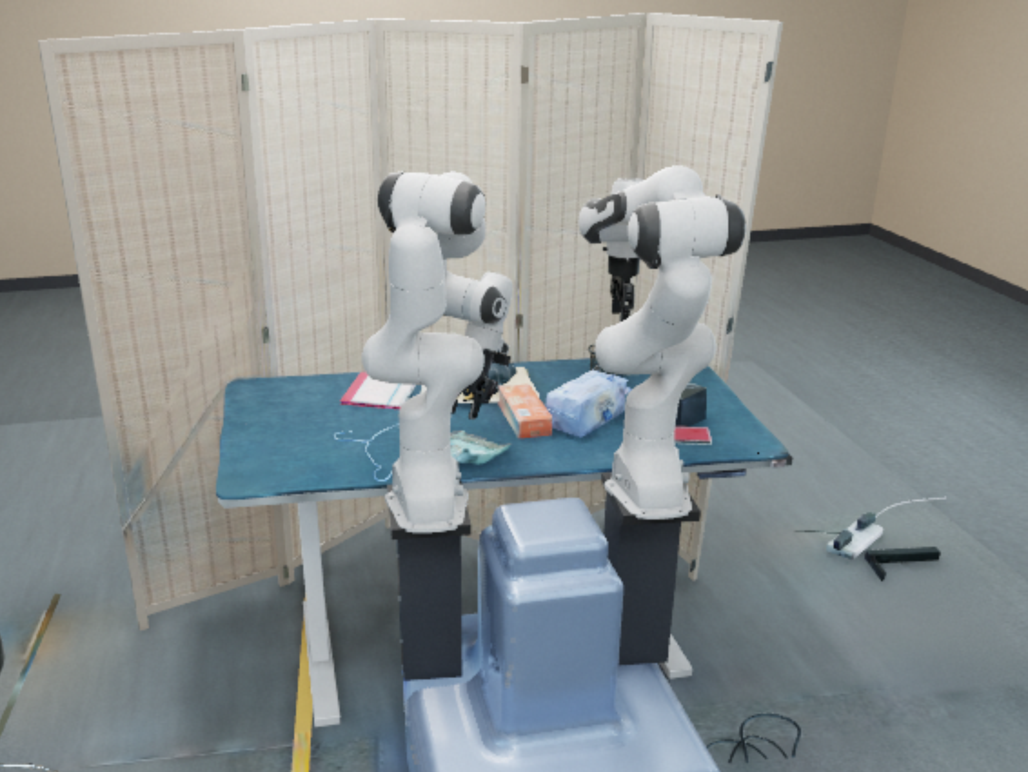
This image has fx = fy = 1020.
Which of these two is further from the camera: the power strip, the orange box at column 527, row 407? The power strip
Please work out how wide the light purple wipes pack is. 0.13m
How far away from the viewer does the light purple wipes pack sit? 2.57m
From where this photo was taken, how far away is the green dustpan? 2.44m
